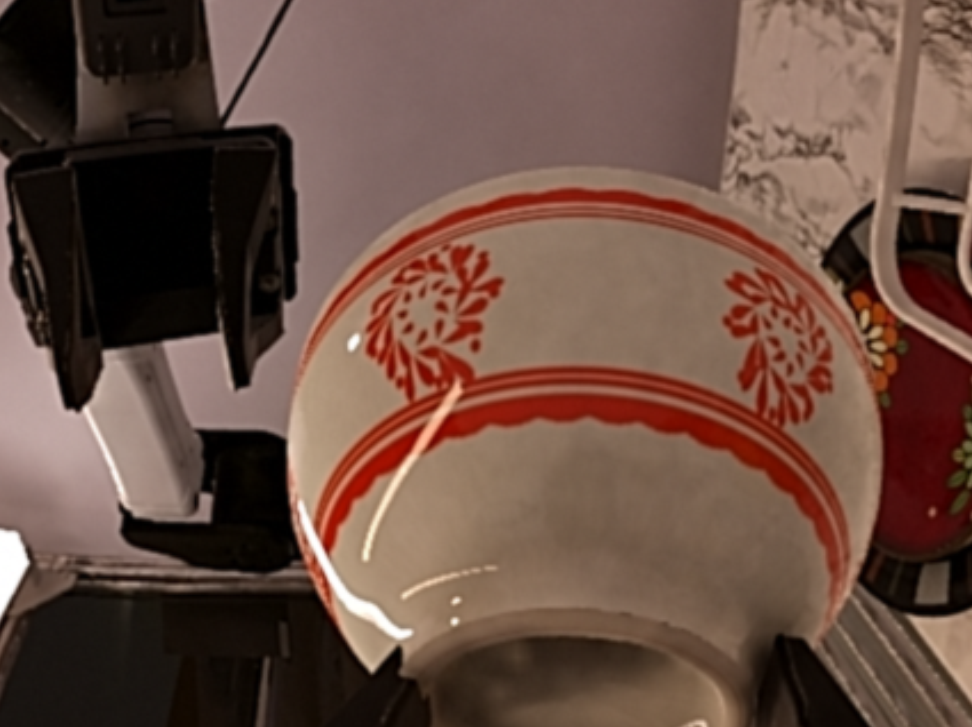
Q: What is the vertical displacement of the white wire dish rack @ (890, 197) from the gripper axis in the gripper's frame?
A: Up 2.7 cm
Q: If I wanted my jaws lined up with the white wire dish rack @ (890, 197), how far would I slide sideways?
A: Right 10.3 cm
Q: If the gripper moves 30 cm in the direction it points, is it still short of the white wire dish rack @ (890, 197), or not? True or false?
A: False
